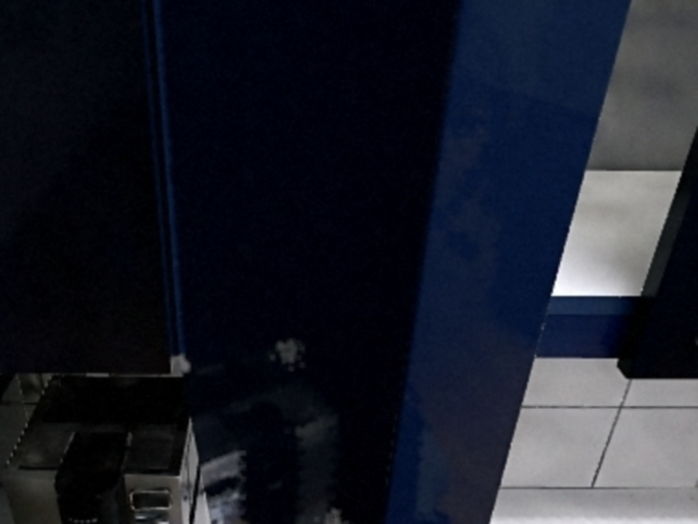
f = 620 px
Could you estimate how much farther the spot at (x=682, y=486) is from the camera than the spot at (x=487, y=342)? Answer in a sentence.
How much farther the spot at (x=682, y=486) is than the spot at (x=487, y=342) from the camera: 119.4cm.
Work out how far the spot at (x=513, y=208) is from the camera's viewpoint. Answer in a sentence.
Measured from the camera, the spot at (x=513, y=208) is 7.9cm away.
Where along the depth axis is the spot at (x=660, y=420), counting from the camera? Answer in a sentence.
From the lens, the spot at (x=660, y=420) is about 119.0cm away.
Of the two, the spot at (x=480, y=394) and the spot at (x=627, y=493), which one is farther back? Answer in a sentence.
Between the spot at (x=480, y=394) and the spot at (x=627, y=493), the one lying at greater depth is the spot at (x=627, y=493).
Distance of the spot at (x=465, y=89) from the lens? Answer in a sentence.
The distance from the camera to the spot at (x=465, y=89) is 6.9cm.
